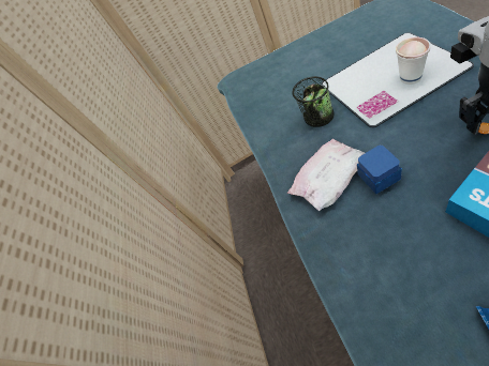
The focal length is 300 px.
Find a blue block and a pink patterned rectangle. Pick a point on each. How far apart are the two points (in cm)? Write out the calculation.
Blue block: pixel (382, 176), depth ≈ 57.9 cm
Pink patterned rectangle: pixel (371, 111), depth ≈ 74.2 cm
Offset across the image ≈ 15.1 cm
Depth offset = 74.2 − 57.9 = 16.3 cm
Total distance = √(offset across the image² + depth offset²) = √(15.1² + 16.3²) = 22.2 cm
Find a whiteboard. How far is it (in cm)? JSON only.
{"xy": [357, 85], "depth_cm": 81.6}
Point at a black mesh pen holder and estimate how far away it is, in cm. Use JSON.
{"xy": [310, 123], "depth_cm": 78.6}
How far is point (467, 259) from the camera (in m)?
0.501
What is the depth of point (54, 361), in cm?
35.7
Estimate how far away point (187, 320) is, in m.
0.698
